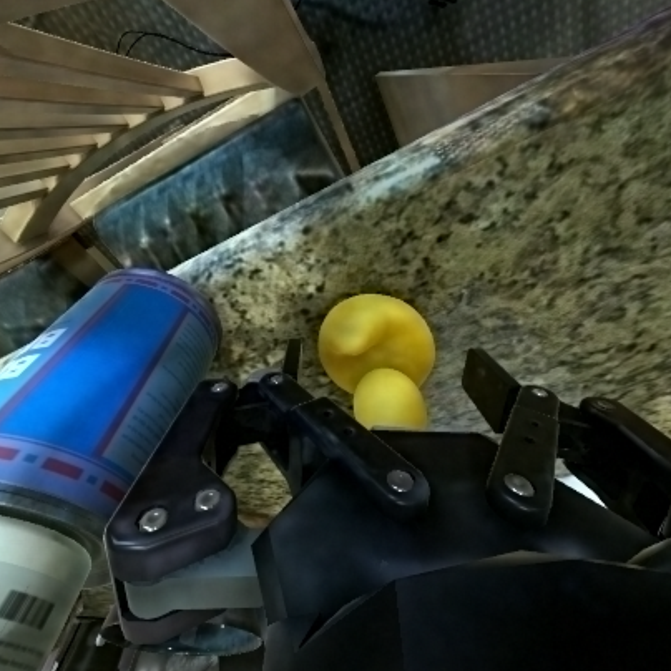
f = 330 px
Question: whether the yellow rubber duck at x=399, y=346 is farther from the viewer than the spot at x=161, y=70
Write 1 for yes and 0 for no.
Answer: 0

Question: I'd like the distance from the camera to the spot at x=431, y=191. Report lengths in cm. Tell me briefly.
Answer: The distance from the camera to the spot at x=431, y=191 is 14.2 centimeters.

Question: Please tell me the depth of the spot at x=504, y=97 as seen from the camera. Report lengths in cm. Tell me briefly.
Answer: The range from the camera to the spot at x=504, y=97 is 13.4 centimeters.

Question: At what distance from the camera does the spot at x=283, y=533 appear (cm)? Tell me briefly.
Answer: From where the picture was taken, the spot at x=283, y=533 is about 6.8 centimeters away.

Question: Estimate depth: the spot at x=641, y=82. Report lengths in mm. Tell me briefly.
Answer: Measured from the camera, the spot at x=641, y=82 is 117 millimeters away.

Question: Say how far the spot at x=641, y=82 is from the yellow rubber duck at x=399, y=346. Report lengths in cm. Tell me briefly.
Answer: The distance from the spot at x=641, y=82 to the yellow rubber duck at x=399, y=346 is 13.8 centimeters.

